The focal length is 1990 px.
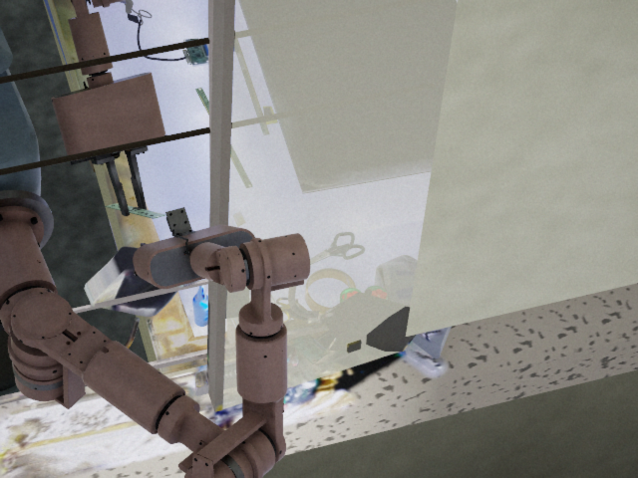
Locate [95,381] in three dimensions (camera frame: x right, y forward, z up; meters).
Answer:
(-0.297, 2.639, -0.190)

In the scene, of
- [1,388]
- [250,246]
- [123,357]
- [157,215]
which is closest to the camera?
[250,246]

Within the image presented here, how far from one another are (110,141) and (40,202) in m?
0.139

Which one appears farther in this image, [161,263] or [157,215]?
[157,215]

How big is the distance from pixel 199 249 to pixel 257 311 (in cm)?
12.0

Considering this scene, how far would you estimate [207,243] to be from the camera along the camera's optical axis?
2581 mm

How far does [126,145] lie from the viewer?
2715 millimetres

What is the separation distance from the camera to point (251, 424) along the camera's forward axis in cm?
258.2

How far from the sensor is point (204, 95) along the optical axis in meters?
3.617

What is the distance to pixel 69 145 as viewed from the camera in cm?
288.4

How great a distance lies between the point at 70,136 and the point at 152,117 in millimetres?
124

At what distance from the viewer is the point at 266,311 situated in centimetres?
250.2

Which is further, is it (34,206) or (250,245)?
(34,206)

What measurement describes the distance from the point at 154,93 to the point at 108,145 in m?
0.104

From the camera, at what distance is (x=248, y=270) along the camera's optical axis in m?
2.465

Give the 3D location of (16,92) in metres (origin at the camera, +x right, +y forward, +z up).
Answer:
(-0.443, 2.910, 0.215)

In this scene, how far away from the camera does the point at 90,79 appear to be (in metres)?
2.891

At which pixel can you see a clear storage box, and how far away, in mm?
[431, 345], 3270 mm
